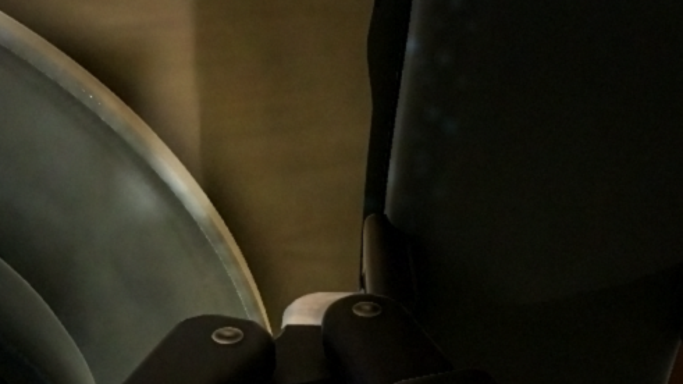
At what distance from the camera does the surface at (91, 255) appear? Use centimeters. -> 23.3
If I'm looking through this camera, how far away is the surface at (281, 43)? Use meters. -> 0.206
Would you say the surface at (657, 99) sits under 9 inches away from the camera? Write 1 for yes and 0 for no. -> 1
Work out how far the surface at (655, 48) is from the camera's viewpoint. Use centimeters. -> 12.4
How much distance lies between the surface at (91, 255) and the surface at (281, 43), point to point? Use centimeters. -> 7.6
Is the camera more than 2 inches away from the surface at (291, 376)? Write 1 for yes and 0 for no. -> 1
